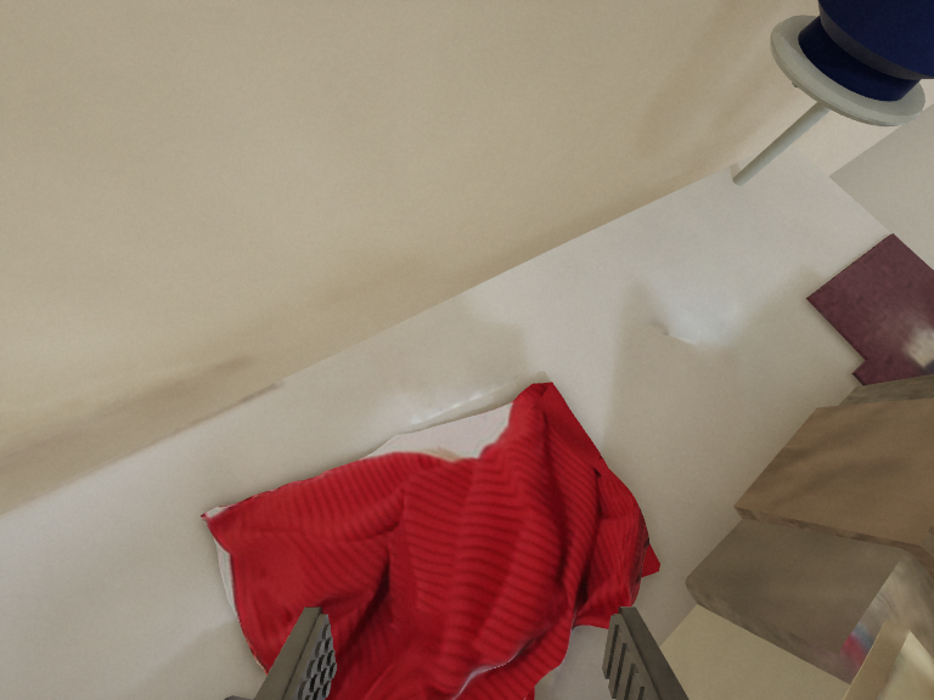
How far past the fingertips, in the pointing direction, is point [774, 698], in cm?
1.4 centimetres

Let me know the depth of point [833, 20]. Measure in cm.
13.4 centimetres

left/right + up/down from the gripper's centerline to point [774, 698]
Measure in cm.
Right: 13.2 centimetres / down: 7.6 centimetres

What is the depth gap between the gripper fingertips and point [894, 511], along the approach direction only, in cm?
5.4 centimetres

Looking at the image, is point [833, 20] situated on the gripper's left or right?
Right

Find the left/right offset of point [894, 511] relative to the tips of the gripper. Measure in cm.
Right: 21.6 centimetres

